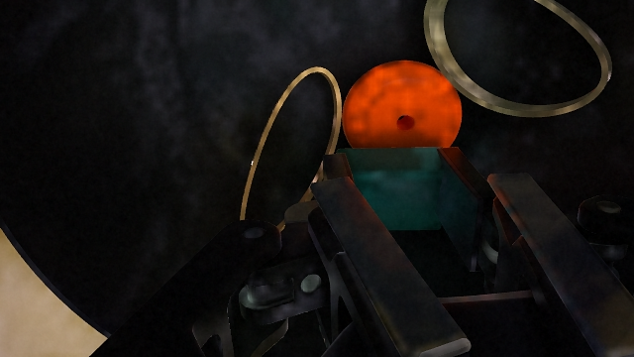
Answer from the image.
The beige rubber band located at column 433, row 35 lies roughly 46 mm from the fingertips.
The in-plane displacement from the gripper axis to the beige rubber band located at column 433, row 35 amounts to 12 mm right and 44 mm up.
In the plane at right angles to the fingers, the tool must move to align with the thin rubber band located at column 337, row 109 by 16 mm left and 20 mm up.
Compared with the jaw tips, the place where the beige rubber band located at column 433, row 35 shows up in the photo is higher.
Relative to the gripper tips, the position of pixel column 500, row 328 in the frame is lower.
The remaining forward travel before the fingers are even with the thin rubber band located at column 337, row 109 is 9 mm.
